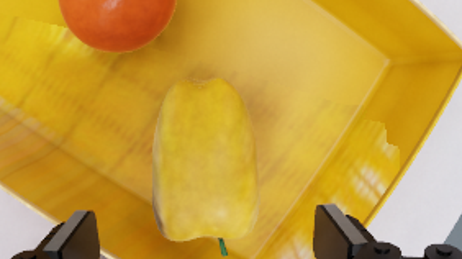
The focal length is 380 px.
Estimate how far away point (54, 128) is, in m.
0.27
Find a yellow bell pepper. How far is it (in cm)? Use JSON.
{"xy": [207, 166], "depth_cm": 21.0}
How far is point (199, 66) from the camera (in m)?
0.26
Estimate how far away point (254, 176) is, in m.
0.22
